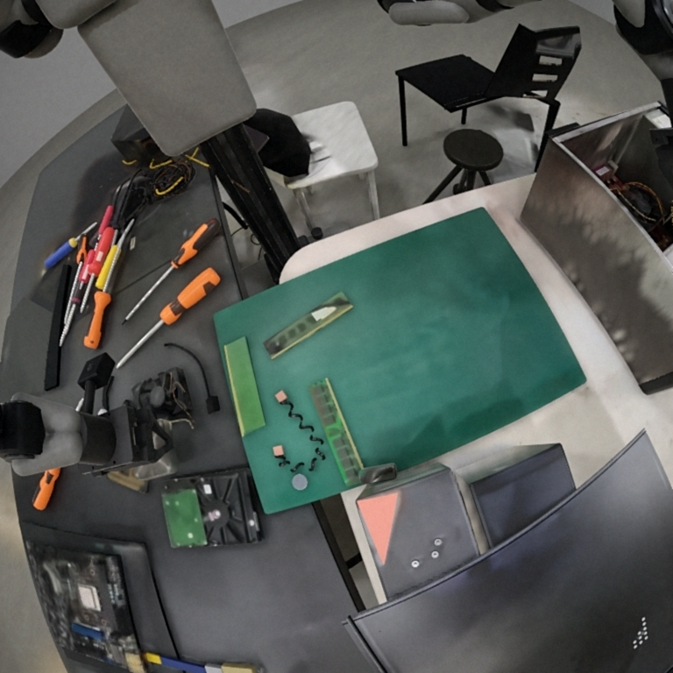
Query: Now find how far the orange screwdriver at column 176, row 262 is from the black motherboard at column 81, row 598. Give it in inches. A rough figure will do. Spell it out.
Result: Twenty-six inches.
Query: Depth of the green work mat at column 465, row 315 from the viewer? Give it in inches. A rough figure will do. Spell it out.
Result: Eighteen inches.
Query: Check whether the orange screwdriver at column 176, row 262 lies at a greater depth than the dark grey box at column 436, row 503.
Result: Yes.
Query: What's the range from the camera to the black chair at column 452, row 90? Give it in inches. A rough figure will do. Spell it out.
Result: Forty-three inches.
